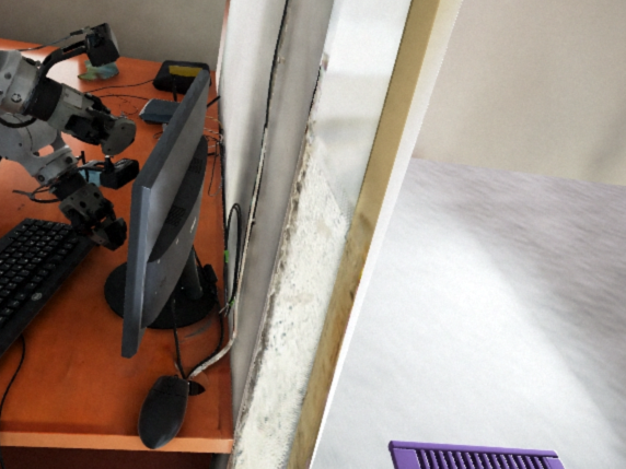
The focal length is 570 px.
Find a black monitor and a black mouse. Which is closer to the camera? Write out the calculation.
Black monitor: at (174, 179), depth ≈ 84.8 cm
Black mouse: at (155, 422), depth ≈ 75.9 cm
Depths: 75.9 < 84.8
Closer: black mouse
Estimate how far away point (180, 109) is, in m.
0.87
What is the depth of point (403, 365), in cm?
208.2
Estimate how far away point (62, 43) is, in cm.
214.0
